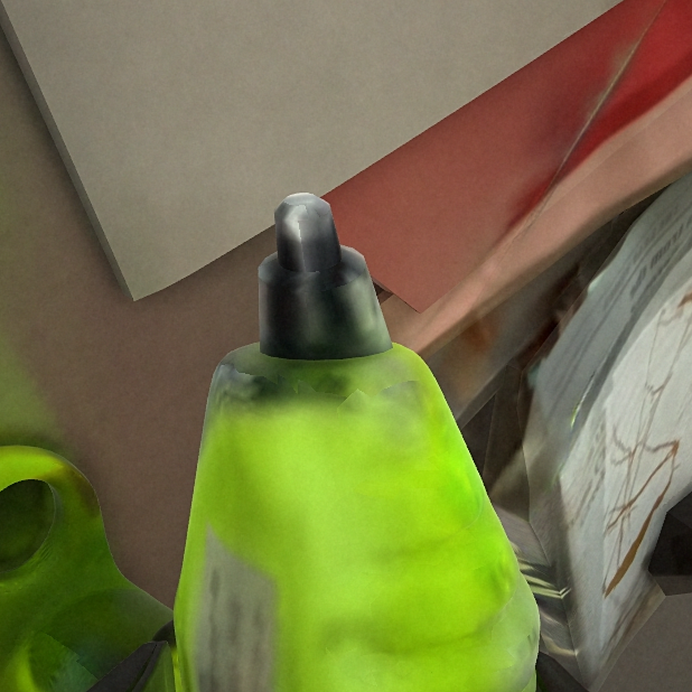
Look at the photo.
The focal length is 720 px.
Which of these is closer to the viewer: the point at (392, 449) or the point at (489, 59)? The point at (392, 449).
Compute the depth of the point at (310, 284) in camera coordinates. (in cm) 7.1 centimeters.
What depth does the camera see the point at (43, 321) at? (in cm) 15.4 centimeters.
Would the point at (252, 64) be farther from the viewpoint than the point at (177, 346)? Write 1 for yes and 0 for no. 0
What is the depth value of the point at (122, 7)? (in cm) 13.2 centimeters.
